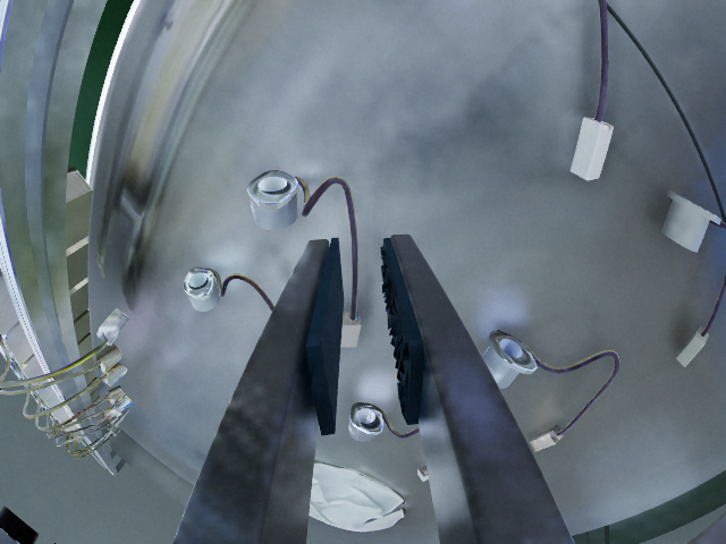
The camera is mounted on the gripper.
Tell me how far into the scene pixel (314, 249) sits, measured from the camera.
A. 2.1 in
B. 5.3 in
C. 8.5 in
D. 3.3 in
D
pixel (81, 186) or the white cloth located at (336, 498) nearer to camera
A. the white cloth located at (336, 498)
B. pixel (81, 186)
B
Please report the distance between the lens and pixel (277, 175).
A. 5.9 in
B. 2.8 in
A
Give me the range from the camera to pixel (25, 354).
A. 22.9 in
B. 10.7 in
C. 2.3 in
D. 5.0 in
D
